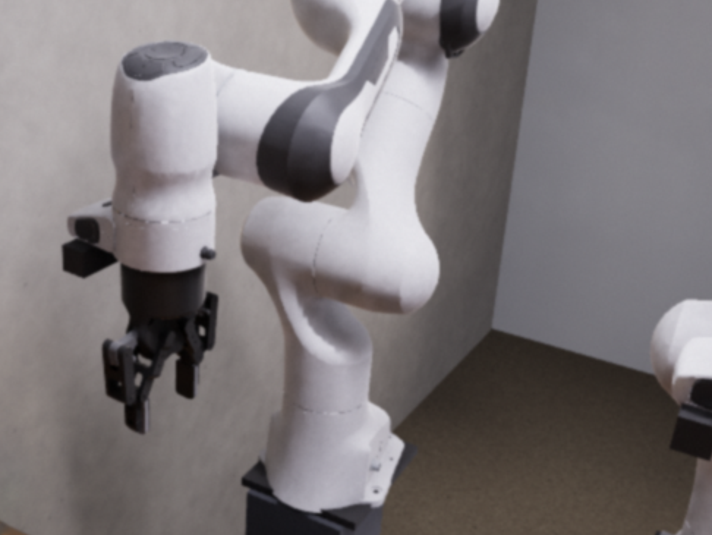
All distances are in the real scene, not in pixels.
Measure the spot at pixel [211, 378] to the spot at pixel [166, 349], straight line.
About 3.7 ft.
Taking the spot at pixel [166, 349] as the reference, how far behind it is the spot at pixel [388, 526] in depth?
About 5.6 ft.
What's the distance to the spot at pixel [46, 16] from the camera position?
About 4.2 ft.
